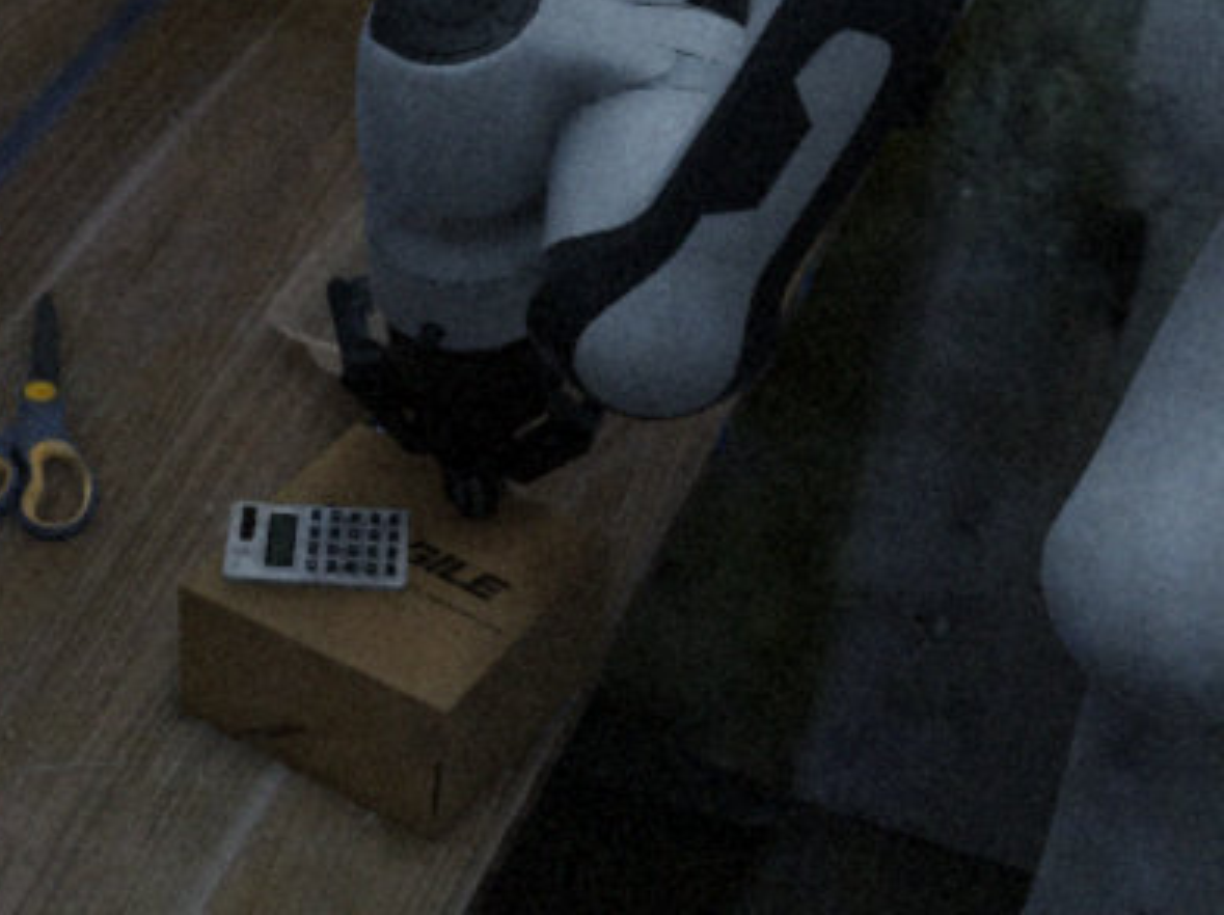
Can you tell how far the calculator is from the camera (m)? Roughly is fine. Digits only. 1.5
